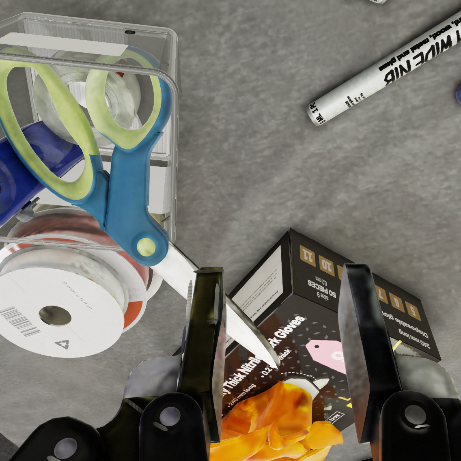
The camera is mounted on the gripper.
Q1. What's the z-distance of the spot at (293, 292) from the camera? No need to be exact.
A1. Approximately 0.31 m

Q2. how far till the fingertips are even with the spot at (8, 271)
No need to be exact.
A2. Approximately 0.11 m

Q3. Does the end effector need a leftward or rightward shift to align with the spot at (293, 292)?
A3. Right

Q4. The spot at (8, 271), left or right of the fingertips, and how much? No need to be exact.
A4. Left: 0.15 m

